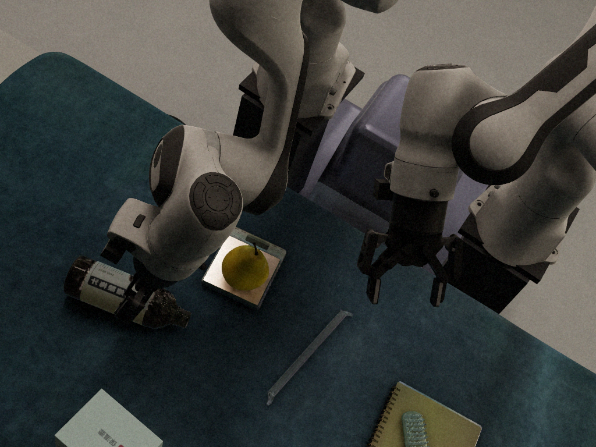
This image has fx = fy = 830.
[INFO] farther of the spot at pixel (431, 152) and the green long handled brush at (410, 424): The green long handled brush at (410, 424).
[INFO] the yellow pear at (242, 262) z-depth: 1.30m.
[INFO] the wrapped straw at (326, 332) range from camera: 1.35m.
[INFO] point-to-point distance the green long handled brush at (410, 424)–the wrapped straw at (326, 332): 0.20m.
